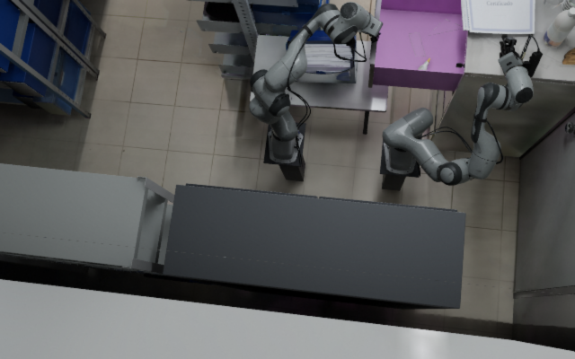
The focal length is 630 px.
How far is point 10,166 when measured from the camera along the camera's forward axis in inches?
84.90

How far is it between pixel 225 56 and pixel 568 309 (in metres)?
2.54

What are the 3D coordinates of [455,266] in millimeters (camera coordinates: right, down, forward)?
(516, 265, 1942)

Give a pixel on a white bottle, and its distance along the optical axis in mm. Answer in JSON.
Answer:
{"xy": [563, 24], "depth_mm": 2524}

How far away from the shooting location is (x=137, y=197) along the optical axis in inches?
82.41

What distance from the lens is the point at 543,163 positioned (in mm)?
3471

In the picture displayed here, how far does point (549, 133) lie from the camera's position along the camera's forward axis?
338.3 centimetres

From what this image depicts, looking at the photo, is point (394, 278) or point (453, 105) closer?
point (394, 278)

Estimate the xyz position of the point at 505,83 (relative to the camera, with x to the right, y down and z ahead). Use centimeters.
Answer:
(96.1, -42.6, 280.1)

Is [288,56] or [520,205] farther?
[520,205]

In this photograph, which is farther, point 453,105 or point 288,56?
point 453,105

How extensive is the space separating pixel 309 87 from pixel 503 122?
1040 mm

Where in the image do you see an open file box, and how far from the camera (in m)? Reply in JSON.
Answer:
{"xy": [330, 77], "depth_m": 3.281}

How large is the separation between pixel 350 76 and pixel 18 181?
177.6 centimetres

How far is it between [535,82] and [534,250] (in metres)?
1.13

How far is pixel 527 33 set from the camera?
2.73m

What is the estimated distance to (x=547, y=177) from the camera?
3365 millimetres

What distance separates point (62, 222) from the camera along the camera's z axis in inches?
82.67

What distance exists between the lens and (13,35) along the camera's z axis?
11.002 ft
